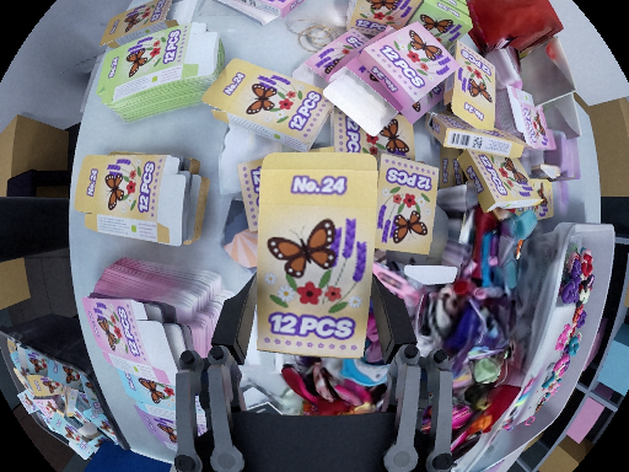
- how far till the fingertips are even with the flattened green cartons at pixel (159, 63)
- Roughly 12.2 cm.
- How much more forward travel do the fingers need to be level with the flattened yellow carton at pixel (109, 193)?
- Roughly 6.7 cm.
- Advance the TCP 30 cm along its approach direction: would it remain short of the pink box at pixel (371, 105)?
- No.
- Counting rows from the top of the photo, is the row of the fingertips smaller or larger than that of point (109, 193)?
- Larger.
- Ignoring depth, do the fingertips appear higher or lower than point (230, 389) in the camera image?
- Higher.
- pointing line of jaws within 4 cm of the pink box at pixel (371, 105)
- No.
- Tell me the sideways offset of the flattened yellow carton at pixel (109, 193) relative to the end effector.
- 21.4 cm left.
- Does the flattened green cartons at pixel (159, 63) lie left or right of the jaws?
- Left.
